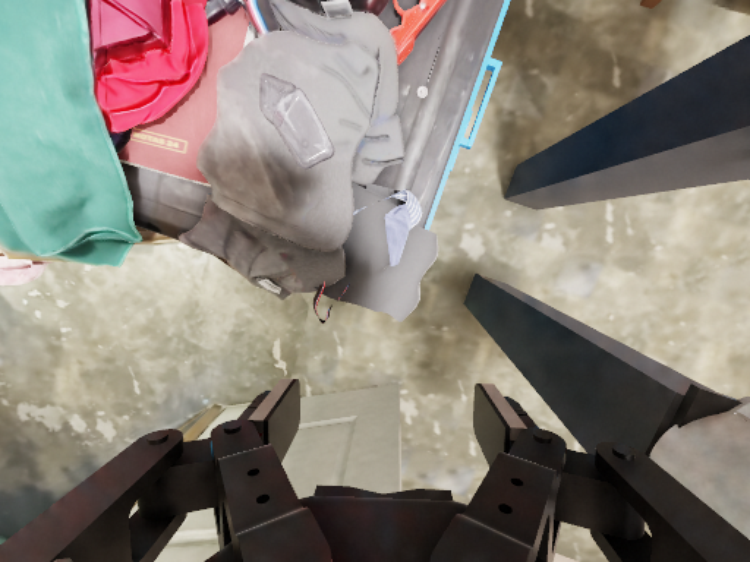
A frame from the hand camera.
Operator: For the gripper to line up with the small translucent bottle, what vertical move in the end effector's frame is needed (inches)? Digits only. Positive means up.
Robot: 7.1
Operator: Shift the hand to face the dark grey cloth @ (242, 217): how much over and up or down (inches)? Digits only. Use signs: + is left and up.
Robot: [5.3, 3.5]
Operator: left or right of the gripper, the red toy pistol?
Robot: right
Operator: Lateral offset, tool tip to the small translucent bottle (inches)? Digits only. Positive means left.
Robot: 3.1
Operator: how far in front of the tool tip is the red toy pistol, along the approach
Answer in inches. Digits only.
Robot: 9.0
